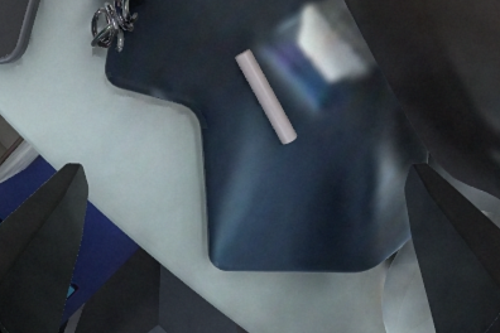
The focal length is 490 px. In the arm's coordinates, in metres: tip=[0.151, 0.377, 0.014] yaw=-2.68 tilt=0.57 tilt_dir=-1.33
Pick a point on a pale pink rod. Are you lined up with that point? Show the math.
Pale pink rod: pixel (277, 110)
Going straight down, the gripper lands at: (231, 158)
Error right in the picture ≈ 0.015 m
Error up in the picture ≈ 0.016 m
Picture right, in the arm's axes = (cos(yaw), sin(yaw)) = (cos(-2.68), sin(-2.68)) = (-0.895, -0.445)
Picture up, in the arm's axes = (-sin(yaw), cos(yaw)) = (0.445, -0.895)
Move = error right × picture right + error up × picture up = 0.015 × (-0.895, -0.445) + 0.016 × (0.445, -0.895) = (-0.006, -0.021) m
New position = tip + move = (0.151, 0.377) + (-0.006, -0.021) = (0.145, 0.356) m
Length of the move = √((-0.006)² + (-0.021)²) = 0.022 m
Lined up (within 0.02 m)? 0.022 ≥ 0.02, so no
